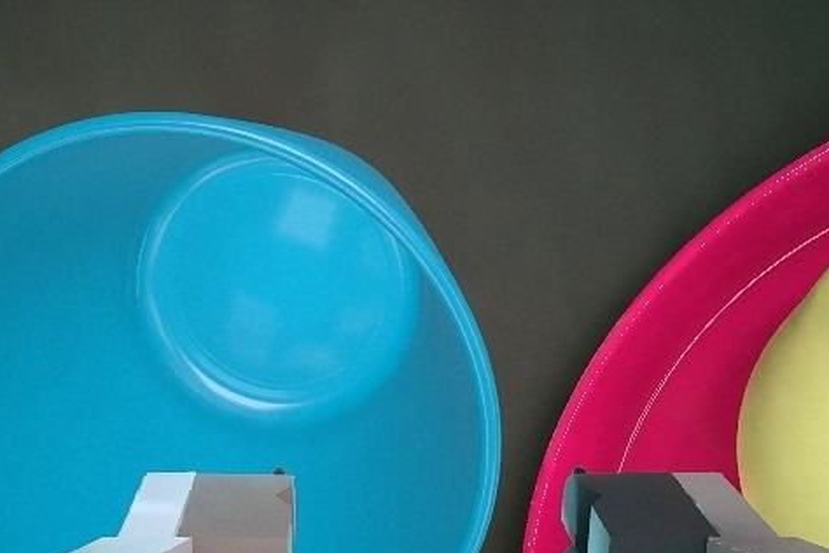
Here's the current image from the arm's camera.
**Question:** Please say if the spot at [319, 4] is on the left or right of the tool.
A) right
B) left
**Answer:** B

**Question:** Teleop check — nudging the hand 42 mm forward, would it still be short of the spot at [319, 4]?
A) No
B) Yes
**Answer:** B

